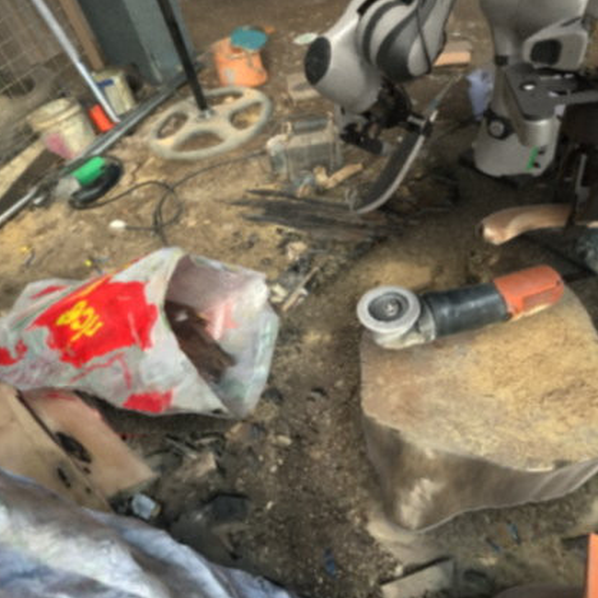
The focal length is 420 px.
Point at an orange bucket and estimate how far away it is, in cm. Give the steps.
Pixel: (240, 68)
Opposite edges: (216, 70), (259, 56)
Apparent size = sqrt((259 - 216)^2 + (70 - 56)^2) = 45 px
True size ≈ 16.7 cm
Distance = focal length * true size / apparent size = 420 * 16.7 / 45 = 155.9 cm
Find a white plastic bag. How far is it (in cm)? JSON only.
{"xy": [116, 366], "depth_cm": 67.7}
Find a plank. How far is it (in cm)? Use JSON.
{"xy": [75, 415], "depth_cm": 73.3}
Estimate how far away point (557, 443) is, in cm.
45.8
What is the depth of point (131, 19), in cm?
155.6
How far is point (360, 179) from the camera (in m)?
1.110
